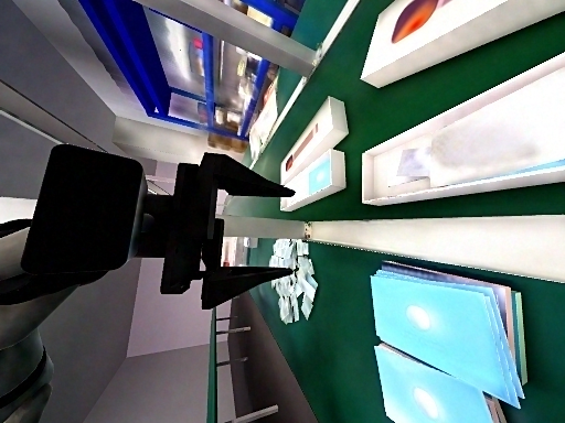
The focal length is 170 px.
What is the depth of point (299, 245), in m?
0.410
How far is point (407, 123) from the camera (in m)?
0.207
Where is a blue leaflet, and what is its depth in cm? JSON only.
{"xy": [414, 327], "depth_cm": 14.2}
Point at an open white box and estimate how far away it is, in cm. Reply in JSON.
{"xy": [391, 192], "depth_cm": 20.3}
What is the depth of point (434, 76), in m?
0.186
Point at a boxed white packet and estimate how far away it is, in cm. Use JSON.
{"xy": [480, 143], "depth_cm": 12.5}
